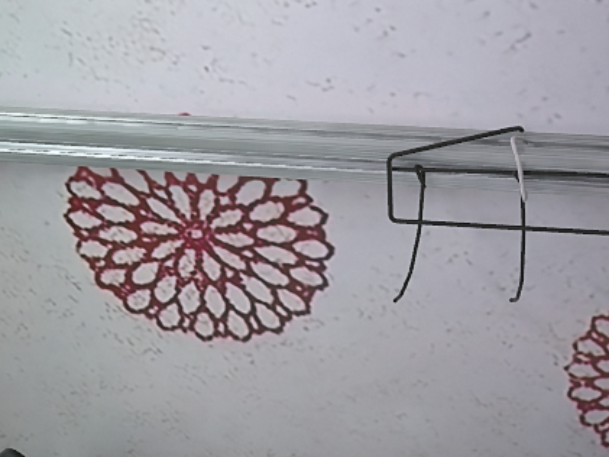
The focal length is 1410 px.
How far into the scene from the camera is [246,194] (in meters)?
1.025

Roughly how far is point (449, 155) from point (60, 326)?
394 mm

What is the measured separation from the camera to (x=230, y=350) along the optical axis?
3.679ft

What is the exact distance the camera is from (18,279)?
3.717 feet

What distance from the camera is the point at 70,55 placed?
99.1 centimetres

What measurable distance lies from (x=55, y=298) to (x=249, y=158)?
0.824 feet

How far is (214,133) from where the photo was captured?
0.967m

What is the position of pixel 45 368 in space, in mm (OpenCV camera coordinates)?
(-217, 117, 1184)

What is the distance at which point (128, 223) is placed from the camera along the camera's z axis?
1.069 metres

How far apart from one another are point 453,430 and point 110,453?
308 millimetres

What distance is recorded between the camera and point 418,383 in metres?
1.093

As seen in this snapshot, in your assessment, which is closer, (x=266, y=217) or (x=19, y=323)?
(x=266, y=217)

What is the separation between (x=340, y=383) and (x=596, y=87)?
13.32 inches

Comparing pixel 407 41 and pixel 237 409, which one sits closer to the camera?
pixel 407 41

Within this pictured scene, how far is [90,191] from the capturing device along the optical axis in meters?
1.060

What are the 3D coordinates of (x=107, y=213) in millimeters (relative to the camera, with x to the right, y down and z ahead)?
(-149, -12, 1068)

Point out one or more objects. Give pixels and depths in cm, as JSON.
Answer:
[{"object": "black wire rack", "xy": [418, 221], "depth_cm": 93.9}]

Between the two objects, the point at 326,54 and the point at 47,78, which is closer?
the point at 326,54
